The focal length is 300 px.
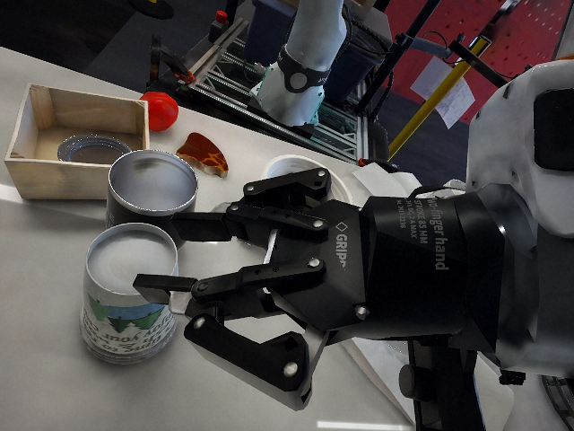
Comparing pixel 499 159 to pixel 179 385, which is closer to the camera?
pixel 499 159

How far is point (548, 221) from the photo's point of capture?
0.355 ft

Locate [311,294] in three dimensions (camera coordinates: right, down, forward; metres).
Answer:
(0.012, 0.037, 0.143)

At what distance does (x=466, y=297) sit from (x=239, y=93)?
751mm

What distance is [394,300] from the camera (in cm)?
12.6

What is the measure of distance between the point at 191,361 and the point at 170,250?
0.141 metres

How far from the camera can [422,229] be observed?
0.418 ft

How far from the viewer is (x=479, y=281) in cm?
11.8

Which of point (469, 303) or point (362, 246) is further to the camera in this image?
point (362, 246)

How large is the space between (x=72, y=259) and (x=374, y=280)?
0.335m

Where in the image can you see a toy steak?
(196,158)

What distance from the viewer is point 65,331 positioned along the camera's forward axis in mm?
287

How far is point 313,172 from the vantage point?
20.2 cm

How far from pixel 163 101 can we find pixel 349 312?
0.445 meters

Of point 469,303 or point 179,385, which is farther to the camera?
point 179,385

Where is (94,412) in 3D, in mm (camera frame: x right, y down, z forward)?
(-166, 170, 261)

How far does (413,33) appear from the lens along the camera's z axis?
78.6cm

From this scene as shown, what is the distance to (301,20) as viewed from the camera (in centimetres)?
59.2
